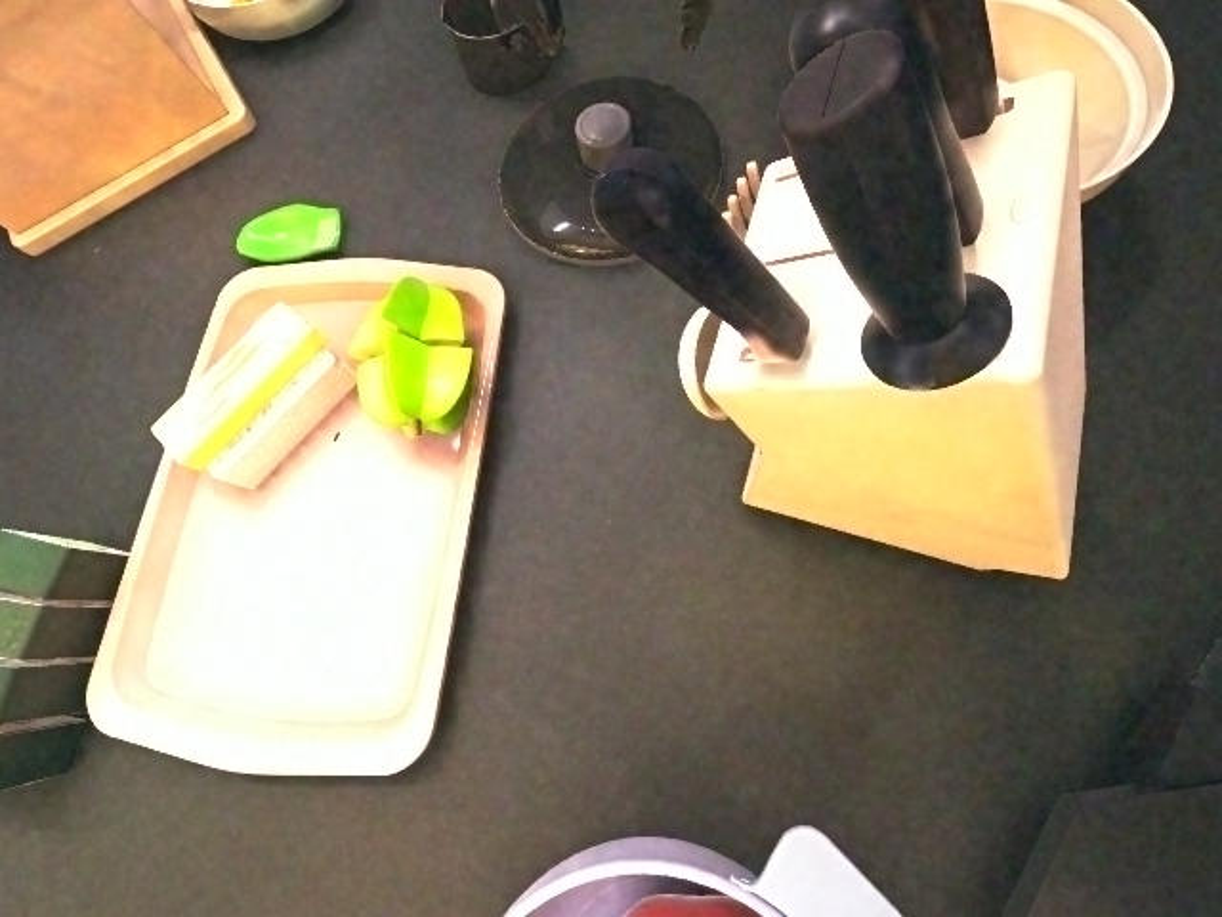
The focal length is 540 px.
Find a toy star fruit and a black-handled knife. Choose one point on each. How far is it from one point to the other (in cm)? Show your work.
Toy star fruit: pixel (430, 400), depth ≈ 21.5 cm
Black-handled knife: pixel (676, 235), depth ≈ 8.5 cm
Offset across the image ≈ 8.3 cm
Depth offset = 21.5 − 8.5 = 13.0 cm
Distance = √(offset across the image² + depth offset²) = √(8.3² + 13.0²) = 15.4 cm
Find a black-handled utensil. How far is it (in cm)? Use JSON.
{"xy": [837, 98], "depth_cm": 6.0}
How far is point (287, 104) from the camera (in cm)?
32.5
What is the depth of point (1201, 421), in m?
0.211
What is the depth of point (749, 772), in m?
0.195
